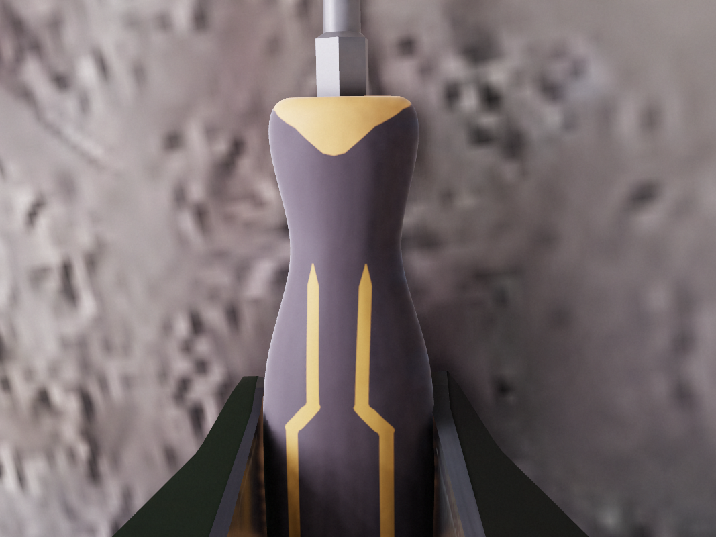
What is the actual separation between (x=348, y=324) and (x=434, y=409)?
2.4 centimetres

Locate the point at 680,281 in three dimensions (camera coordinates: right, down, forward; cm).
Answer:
(5.8, 0.2, 15.0)

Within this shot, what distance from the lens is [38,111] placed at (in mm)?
177

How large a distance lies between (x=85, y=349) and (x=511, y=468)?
0.10m

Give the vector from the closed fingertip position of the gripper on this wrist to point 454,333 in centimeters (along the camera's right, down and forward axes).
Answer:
(2.1, -2.0, -0.1)

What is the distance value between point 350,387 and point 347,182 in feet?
0.11

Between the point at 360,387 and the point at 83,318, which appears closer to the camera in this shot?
the point at 360,387

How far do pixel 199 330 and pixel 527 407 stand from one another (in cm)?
7.1

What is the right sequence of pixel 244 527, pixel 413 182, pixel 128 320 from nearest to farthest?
pixel 244 527, pixel 413 182, pixel 128 320

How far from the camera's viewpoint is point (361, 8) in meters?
0.15

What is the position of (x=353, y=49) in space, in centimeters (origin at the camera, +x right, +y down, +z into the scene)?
(-0.1, -3.6, 13.5)

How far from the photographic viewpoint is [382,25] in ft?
0.50

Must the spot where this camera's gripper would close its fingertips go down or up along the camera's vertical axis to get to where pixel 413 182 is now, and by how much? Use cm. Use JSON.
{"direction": "up", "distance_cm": 4.9}

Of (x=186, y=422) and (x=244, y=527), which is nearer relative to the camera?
(x=244, y=527)

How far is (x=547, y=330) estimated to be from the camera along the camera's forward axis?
0.521 ft

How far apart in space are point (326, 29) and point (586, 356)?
0.253 feet

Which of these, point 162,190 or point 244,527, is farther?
point 162,190

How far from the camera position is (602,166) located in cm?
14.9

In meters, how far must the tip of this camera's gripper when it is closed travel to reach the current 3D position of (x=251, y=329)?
0.03

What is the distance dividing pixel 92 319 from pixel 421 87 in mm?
90

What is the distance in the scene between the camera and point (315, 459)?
136mm

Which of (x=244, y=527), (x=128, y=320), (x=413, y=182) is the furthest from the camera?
(x=128, y=320)

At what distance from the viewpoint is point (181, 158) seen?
171 millimetres

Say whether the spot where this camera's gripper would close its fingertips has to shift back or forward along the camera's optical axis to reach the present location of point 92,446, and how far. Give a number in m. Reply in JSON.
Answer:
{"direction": "forward", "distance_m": 0.029}

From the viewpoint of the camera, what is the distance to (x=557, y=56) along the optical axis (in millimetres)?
146

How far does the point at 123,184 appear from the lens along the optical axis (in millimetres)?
176

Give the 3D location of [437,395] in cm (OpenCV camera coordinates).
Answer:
(1.4, 2.3, 15.1)
